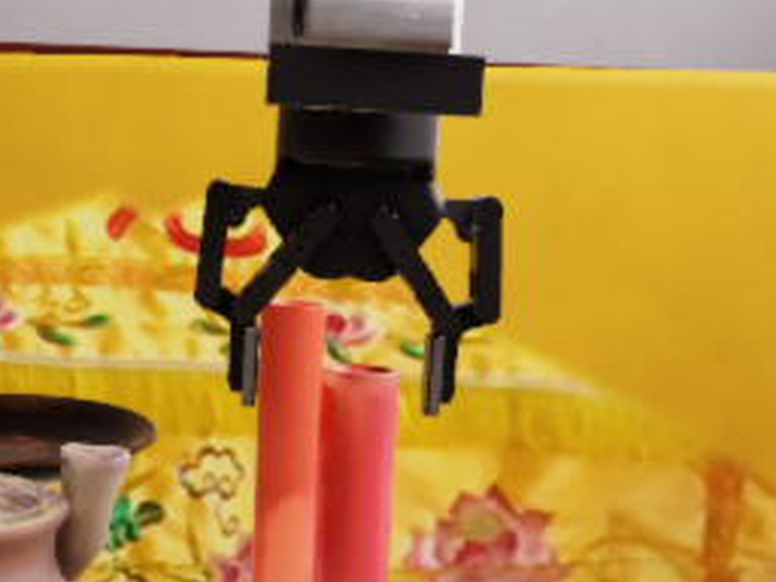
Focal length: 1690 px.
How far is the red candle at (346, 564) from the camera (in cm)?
78.9
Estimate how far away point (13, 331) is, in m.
1.26
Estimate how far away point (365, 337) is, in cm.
127.0
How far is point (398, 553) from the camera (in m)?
1.30
